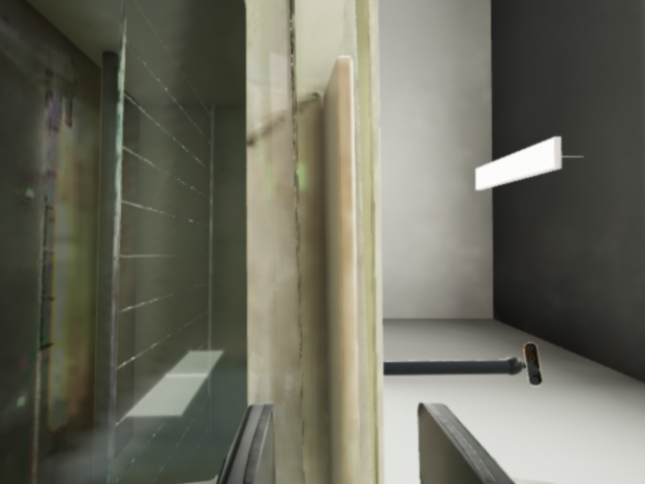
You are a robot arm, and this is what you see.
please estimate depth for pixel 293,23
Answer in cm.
roughly 12.2 cm
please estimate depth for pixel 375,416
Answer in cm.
roughly 12.2 cm
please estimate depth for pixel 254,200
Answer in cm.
roughly 12.1 cm
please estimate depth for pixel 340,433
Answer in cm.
roughly 9.7 cm
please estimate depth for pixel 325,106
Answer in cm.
roughly 11.7 cm
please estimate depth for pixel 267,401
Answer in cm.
roughly 11.9 cm
